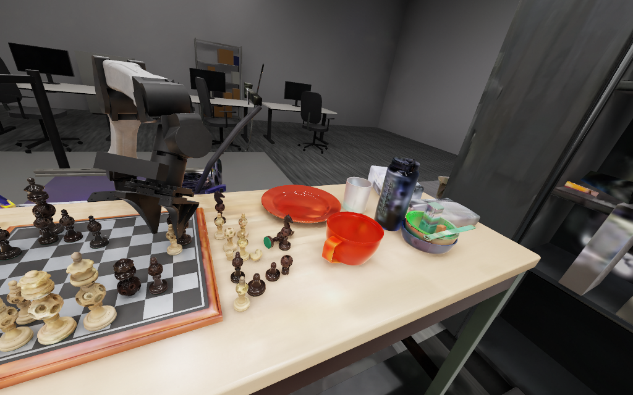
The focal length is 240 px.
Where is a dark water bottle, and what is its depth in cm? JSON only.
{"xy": [385, 213], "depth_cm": 71.6}
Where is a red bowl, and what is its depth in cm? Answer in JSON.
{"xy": [345, 236], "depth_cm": 65.8}
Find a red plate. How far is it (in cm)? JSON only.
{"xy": [316, 205], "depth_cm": 81.2}
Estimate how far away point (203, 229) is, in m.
0.592
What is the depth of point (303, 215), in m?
0.744
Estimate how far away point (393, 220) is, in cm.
71.5
